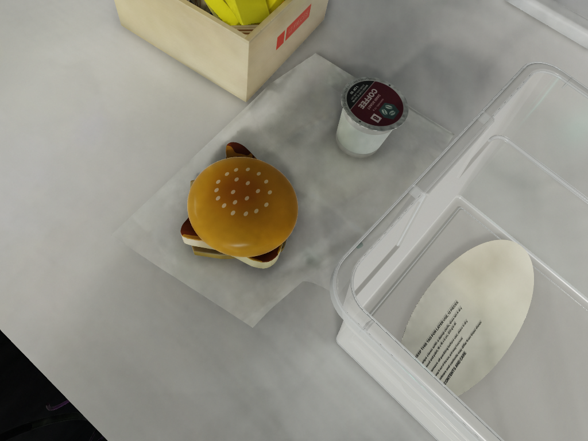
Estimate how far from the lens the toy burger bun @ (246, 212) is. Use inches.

~9.7 in

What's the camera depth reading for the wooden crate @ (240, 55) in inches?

~11.5 in

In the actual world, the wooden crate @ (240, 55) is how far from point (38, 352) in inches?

~9.2 in

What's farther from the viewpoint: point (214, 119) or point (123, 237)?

point (214, 119)

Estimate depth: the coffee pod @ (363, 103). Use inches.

~11.3 in

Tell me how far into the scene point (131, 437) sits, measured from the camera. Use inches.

~8.8 in

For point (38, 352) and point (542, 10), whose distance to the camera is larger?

point (542, 10)

